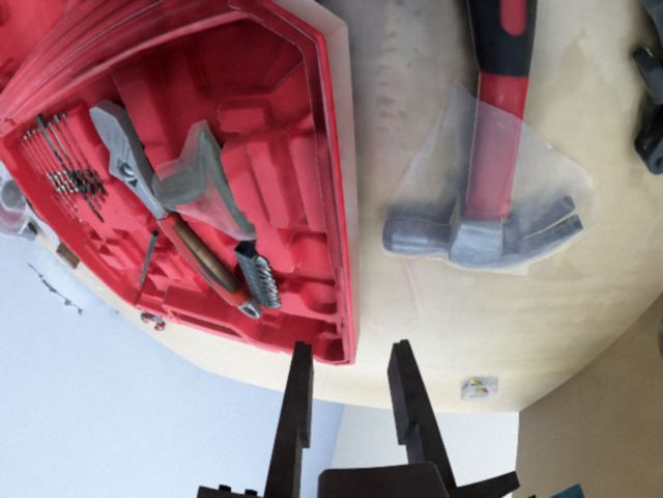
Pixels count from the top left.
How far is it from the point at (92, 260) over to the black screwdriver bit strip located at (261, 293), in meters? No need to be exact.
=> 0.22 meters
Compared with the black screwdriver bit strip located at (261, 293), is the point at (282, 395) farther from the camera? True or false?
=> true
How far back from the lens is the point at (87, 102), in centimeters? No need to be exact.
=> 11 centimeters
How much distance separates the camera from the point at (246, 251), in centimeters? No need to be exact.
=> 17 centimeters
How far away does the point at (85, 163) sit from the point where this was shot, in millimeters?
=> 139 millimeters
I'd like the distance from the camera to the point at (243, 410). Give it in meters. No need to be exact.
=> 1.19 meters
